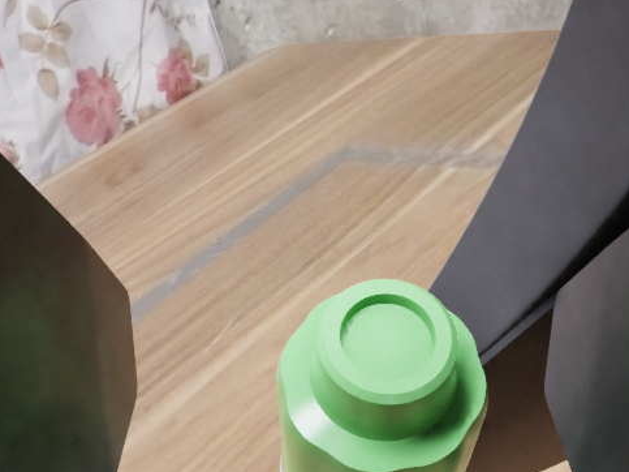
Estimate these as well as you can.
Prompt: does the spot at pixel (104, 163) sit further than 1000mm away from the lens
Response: No

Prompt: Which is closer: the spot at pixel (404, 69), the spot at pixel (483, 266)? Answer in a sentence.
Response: I'd say the spot at pixel (483, 266).

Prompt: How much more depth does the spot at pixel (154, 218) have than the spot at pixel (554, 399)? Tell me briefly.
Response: 546mm, approximately.

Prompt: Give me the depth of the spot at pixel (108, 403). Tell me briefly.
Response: 84mm from the camera.

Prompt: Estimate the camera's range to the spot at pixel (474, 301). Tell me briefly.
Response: Close to 112mm.

